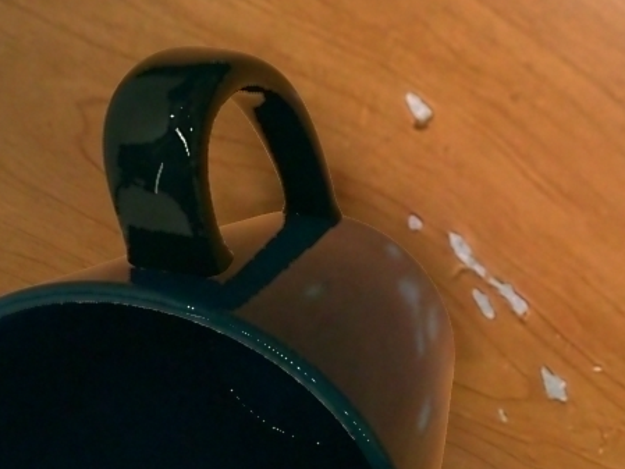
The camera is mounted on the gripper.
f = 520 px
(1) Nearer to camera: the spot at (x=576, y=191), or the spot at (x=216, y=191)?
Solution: spot at (x=576, y=191)
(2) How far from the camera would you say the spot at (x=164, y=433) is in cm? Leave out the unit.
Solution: 15.3
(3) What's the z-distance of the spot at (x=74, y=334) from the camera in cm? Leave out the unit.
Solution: 12.4
